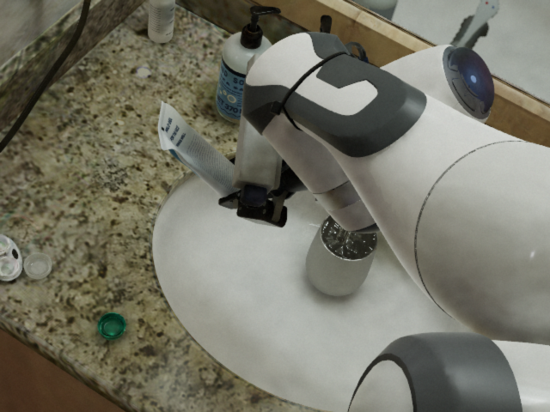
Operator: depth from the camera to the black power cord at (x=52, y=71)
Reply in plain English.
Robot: Somewhere near 1.000 m.
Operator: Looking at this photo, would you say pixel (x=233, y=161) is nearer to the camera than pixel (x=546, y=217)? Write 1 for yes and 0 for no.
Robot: 0
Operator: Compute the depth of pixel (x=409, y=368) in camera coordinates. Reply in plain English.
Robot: Depth: 0.347 m.
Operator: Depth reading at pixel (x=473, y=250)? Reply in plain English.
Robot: The camera is 0.424 m from pixel (x=473, y=250).
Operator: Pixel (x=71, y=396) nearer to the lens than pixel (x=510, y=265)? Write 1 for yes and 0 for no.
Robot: 0
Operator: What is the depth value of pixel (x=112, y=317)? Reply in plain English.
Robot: Looks like 0.991 m.
